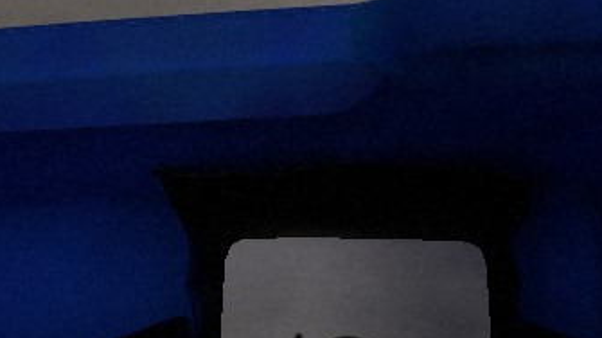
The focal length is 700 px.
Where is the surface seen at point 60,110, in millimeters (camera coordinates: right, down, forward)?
(-41, -10, 119)

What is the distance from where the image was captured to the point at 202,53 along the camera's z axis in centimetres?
11.8

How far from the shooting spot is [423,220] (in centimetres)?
14.7

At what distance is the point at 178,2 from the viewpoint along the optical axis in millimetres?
191

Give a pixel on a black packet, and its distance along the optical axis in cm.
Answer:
[410, 313], 13.9 cm

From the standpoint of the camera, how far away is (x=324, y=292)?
0.464 ft

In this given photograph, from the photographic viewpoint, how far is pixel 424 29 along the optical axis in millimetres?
106

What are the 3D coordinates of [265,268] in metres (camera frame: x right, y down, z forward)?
(-0.007, 0.021, 0.144)

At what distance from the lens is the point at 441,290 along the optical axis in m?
0.141

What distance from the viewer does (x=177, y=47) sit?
0.388 feet

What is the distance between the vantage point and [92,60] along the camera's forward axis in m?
0.119

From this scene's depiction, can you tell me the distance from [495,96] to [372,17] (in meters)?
0.027

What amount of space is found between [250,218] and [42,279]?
72mm
